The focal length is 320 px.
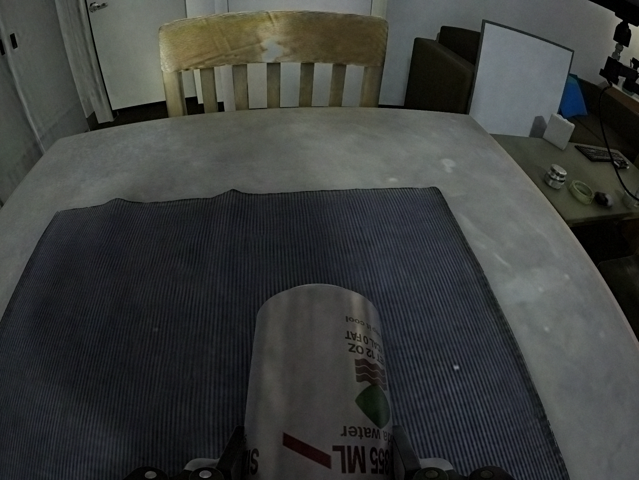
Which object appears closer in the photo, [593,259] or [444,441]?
[444,441]

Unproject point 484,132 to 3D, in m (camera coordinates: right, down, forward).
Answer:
(0.272, -0.177, 0.465)

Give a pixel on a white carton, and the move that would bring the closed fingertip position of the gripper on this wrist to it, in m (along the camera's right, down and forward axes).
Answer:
(555, 130), offset (1.103, -0.606, 1.040)

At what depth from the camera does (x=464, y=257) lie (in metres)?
0.270

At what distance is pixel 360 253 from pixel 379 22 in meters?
0.466

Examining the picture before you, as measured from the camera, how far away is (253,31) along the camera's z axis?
490 millimetres

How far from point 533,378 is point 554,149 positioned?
4.745 ft

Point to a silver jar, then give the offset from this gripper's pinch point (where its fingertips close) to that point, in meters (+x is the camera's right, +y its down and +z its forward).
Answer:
(555, 178), offset (0.824, -0.310, 0.778)

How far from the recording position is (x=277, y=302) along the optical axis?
0.149 meters

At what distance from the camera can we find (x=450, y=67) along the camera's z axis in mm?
1311

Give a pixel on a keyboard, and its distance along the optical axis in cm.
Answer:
[595,156], 117.5 cm

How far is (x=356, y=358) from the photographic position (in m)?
0.125

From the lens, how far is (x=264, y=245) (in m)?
0.271

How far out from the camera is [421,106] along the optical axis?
1.706 meters

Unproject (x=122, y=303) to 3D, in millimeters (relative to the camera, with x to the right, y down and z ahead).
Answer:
(-157, 50, 221)

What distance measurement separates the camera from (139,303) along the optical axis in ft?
0.732

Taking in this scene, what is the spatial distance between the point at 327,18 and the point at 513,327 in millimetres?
555

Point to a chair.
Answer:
(221, 42)

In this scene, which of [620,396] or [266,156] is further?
[266,156]

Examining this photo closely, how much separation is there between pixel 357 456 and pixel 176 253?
223mm

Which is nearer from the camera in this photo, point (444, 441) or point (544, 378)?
point (444, 441)
